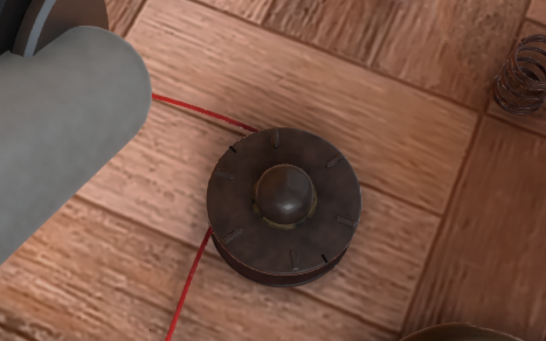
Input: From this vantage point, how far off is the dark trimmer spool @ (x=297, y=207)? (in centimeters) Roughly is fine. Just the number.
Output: 25
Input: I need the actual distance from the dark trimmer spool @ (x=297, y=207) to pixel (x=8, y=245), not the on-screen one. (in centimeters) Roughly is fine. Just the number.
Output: 15
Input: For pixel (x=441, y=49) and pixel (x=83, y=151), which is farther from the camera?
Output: pixel (x=441, y=49)
